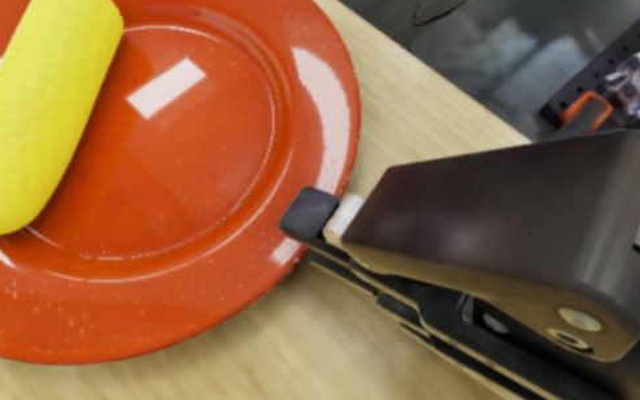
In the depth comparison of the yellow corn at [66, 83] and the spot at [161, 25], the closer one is the yellow corn at [66, 83].
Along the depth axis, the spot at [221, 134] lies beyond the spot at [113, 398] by 1.8 in.
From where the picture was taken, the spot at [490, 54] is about 13.5 in away.
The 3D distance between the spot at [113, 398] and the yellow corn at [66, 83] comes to 6.3 in.
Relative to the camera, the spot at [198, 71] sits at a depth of 8.2 in.
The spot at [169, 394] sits 5.9 in from the camera.
